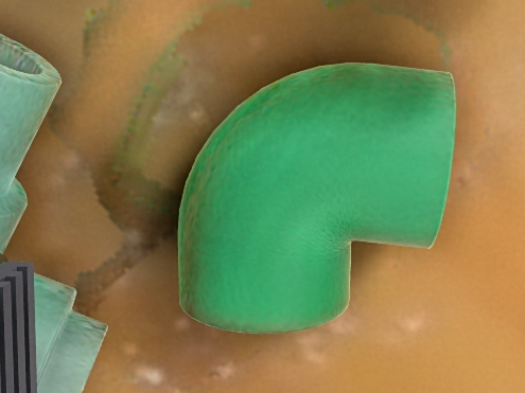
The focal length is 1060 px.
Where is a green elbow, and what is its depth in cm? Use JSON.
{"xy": [347, 176], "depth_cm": 15.1}
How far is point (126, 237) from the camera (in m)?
0.18
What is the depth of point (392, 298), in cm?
18.7
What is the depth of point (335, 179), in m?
0.15
